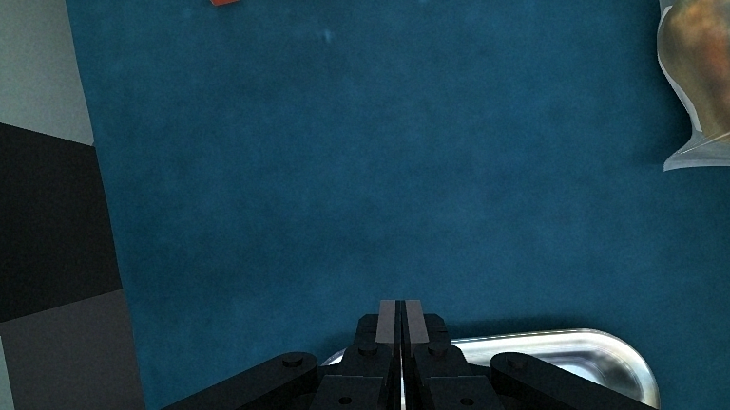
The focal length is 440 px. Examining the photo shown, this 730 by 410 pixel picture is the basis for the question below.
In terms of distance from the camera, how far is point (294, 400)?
102 millimetres

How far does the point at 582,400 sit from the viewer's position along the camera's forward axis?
0.088 metres

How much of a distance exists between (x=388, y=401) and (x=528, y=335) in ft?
0.490

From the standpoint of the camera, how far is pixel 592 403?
0.285 feet

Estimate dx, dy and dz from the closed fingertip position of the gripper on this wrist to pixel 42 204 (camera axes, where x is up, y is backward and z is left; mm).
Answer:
(44, -197, 265)

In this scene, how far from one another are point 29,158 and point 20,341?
736mm

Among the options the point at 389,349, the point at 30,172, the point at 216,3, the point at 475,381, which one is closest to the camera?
the point at 475,381

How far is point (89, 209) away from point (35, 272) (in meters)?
0.089

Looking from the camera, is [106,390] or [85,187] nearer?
[85,187]

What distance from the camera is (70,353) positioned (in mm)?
865

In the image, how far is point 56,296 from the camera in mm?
345

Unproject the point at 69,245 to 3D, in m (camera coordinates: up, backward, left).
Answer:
(-0.034, -0.370, 0.246)

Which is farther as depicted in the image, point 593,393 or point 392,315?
point 392,315

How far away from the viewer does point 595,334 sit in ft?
0.764

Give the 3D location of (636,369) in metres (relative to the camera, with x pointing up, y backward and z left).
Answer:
(-0.086, -0.232, -0.142)

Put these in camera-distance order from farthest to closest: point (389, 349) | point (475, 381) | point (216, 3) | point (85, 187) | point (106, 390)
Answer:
point (106, 390) > point (85, 187) > point (216, 3) > point (389, 349) > point (475, 381)

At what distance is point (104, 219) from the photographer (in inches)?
16.63

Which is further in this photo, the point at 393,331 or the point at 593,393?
the point at 393,331

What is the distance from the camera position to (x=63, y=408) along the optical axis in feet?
2.828

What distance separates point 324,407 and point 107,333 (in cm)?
95.2

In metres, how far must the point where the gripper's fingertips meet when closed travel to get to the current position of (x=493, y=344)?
0.105

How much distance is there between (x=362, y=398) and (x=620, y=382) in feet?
0.719

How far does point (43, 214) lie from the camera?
346 millimetres

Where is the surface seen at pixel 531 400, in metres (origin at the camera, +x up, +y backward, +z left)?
(-0.042, -0.094, -0.035)

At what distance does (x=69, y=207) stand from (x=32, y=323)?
673mm

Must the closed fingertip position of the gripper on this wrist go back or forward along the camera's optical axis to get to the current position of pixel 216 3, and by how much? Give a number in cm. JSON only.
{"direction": "forward", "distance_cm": 10.9}

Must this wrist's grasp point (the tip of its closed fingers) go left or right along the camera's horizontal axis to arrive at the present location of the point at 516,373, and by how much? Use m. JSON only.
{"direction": "right", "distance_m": 0.022}
